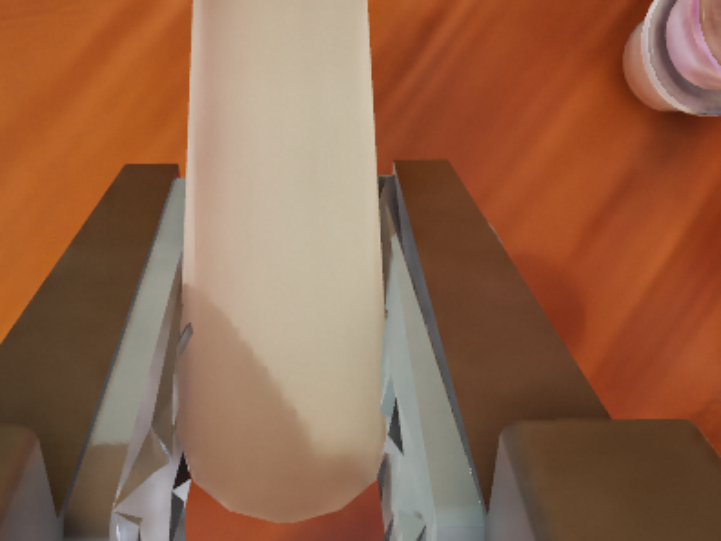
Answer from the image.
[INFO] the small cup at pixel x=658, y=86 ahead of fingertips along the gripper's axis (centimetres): 17
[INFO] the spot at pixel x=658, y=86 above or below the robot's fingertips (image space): above
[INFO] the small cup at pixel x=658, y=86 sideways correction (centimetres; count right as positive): +10
